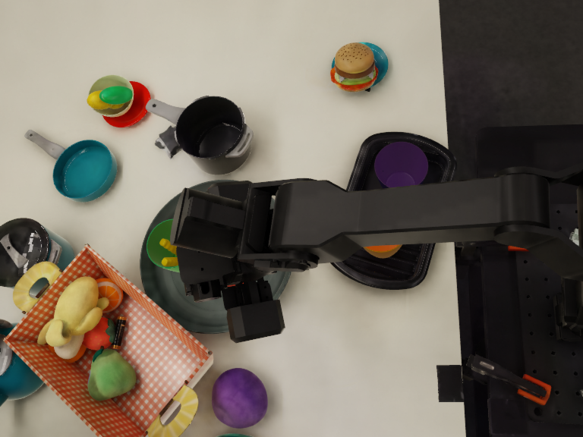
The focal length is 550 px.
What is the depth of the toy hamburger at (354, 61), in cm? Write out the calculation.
Real span ≈ 8.1 cm
Edges: (354, 42), (354, 91)
Apparent span = 91 - 42 = 49 px
Depth = focal length · real span / apparent span = 550 · 8.1 / 49 = 90.9 cm
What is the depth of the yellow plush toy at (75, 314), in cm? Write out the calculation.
Real span ≈ 11.5 cm
Edges: (54, 350), (96, 281)
Apparent span = √((96 - 54)² + (350 - 281)²) = 81 px
Depth = focal length · real span / apparent span = 550 · 11.5 / 81 = 78.1 cm
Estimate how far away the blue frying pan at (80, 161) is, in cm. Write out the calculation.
Real span ≈ 9.5 cm
Edges: (63, 195), (72, 144)
Apparent span = √((72 - 63)² + (195 - 144)²) = 52 px
Depth = focal length · real span / apparent span = 550 · 9.5 / 52 = 100.5 cm
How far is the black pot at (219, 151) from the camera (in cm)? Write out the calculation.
Real span ≈ 11.2 cm
Edges: (180, 146), (230, 100)
Apparent span = √((230 - 180)² + (146 - 100)²) = 68 px
Depth = focal length · real span / apparent span = 550 · 11.2 / 68 = 90.6 cm
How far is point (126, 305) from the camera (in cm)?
88.1
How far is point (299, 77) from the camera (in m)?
0.981
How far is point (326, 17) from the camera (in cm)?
101.6
